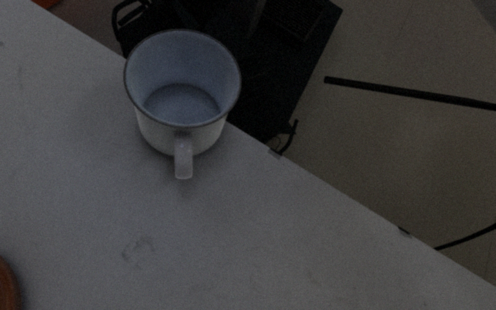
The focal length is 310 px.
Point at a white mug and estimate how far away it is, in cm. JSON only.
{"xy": [205, 81], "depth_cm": 37.3}
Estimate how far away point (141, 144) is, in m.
0.358
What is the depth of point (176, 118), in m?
0.374
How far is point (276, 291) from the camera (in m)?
0.341
